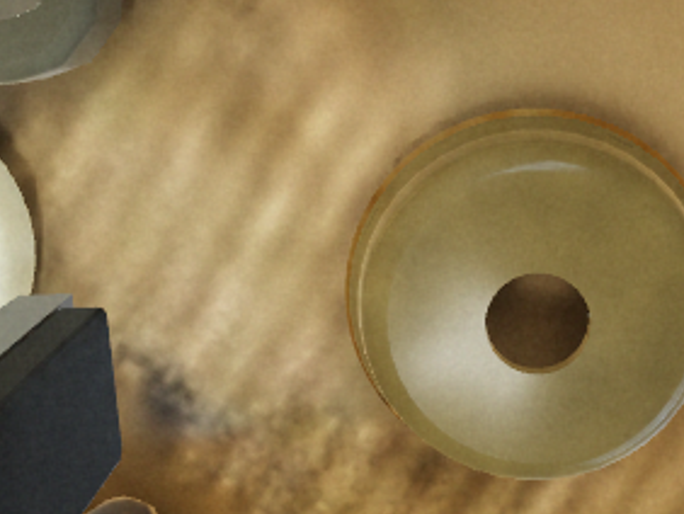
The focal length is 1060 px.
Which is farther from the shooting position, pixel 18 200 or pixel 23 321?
pixel 18 200

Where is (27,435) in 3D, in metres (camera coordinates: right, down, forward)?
(-0.019, 0.011, 0.068)

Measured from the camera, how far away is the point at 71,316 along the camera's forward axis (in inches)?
3.10

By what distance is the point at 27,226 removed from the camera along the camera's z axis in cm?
12.9

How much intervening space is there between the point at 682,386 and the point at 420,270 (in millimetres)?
31

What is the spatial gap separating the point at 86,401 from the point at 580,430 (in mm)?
58

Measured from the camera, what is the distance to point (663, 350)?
11.1 centimetres

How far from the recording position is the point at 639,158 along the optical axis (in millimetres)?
114

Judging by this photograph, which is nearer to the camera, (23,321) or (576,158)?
(23,321)

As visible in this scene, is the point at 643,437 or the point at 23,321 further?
the point at 643,437

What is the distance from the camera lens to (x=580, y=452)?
11.5cm

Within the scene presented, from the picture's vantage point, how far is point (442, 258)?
4.41 inches

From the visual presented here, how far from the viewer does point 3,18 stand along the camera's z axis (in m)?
0.113

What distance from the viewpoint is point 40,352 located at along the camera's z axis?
7.2cm

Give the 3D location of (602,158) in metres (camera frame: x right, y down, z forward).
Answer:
(0.027, -0.010, 0.109)
